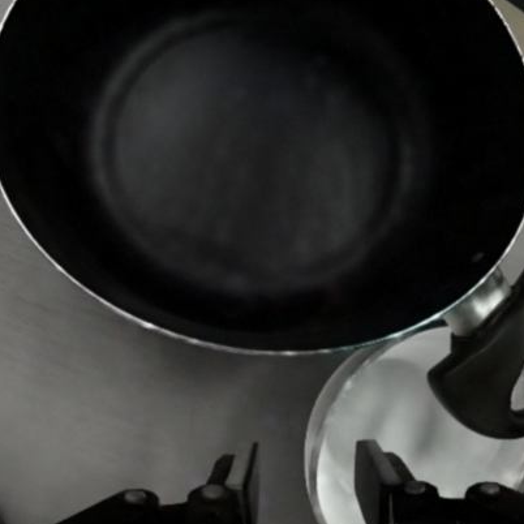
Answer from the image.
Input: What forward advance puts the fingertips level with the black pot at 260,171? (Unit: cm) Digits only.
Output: 9.0
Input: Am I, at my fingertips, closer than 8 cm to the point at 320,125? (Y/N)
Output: N.
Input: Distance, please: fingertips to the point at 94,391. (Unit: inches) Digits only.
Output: 5.5
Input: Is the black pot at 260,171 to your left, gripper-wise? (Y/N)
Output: Y.
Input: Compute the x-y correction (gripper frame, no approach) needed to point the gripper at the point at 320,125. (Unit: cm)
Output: right by 1.3 / up by 17.0
